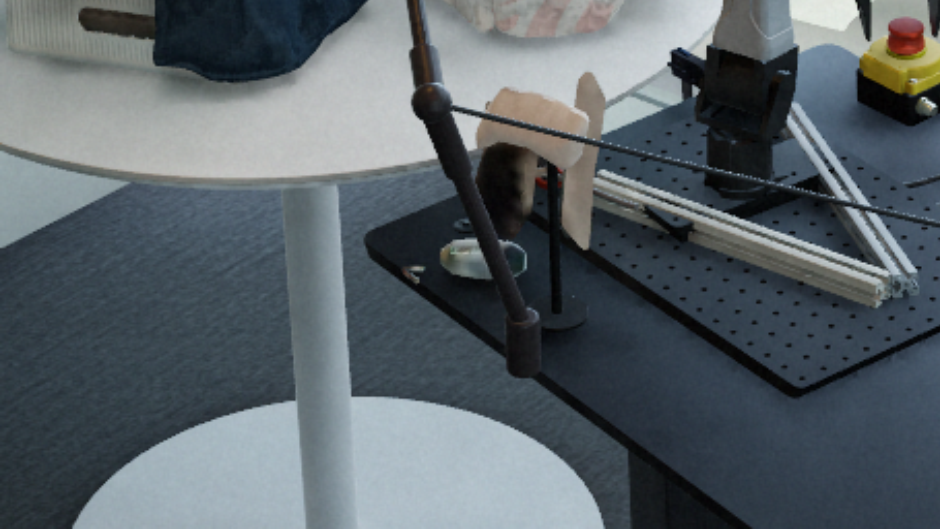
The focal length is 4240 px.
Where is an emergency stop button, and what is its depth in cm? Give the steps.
Pixel: (910, 83)
Opposite edges: (871, 43), (939, 111)
Span in the image = √((939 - 871)² + (111 - 43)²) = 96 px
True span ≈ 10.1 cm
Distance = focal length · true span / span in the image = 4240 · 10.1 / 96 = 446.1 cm
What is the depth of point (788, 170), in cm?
412.1
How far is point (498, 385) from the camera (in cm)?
537.0
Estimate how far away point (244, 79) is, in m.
4.340
